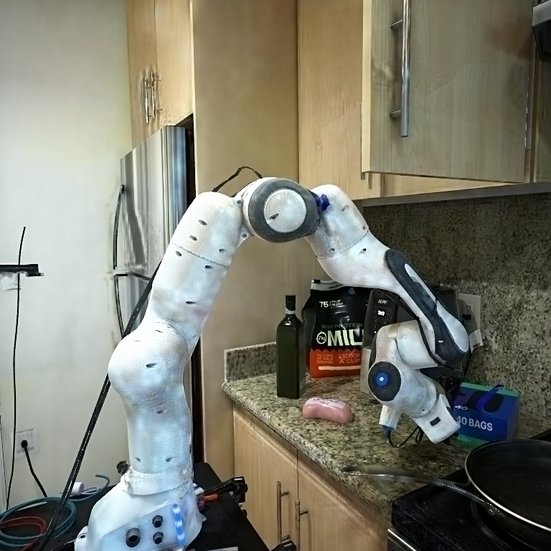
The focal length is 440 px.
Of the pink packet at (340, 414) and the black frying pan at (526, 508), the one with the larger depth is the pink packet.
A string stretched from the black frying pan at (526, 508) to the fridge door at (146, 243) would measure 4 feet.
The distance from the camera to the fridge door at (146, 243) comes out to 5 feet.
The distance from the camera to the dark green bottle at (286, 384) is 4 feet.
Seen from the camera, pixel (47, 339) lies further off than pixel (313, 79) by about 2 feet.
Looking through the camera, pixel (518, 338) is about 4 feet away.
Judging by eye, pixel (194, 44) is 4 feet from the camera.
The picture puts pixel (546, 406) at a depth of 4 feet.
